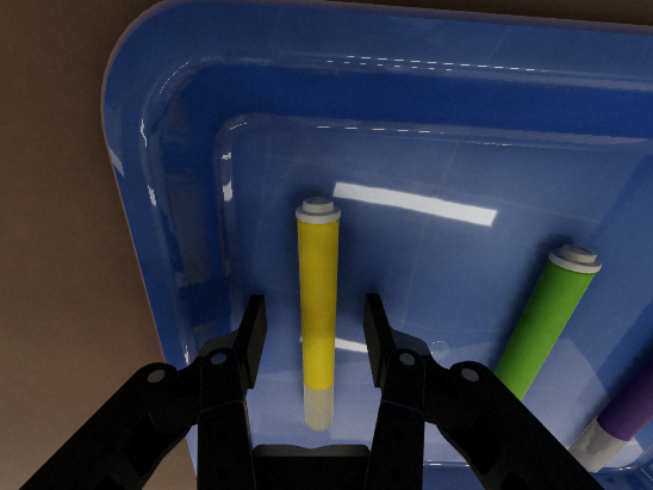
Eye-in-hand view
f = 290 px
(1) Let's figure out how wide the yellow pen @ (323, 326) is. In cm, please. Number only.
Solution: 1.6
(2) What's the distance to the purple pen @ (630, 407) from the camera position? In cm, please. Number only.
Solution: 15.9
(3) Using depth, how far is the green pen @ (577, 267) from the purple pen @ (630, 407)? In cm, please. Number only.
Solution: 11.3
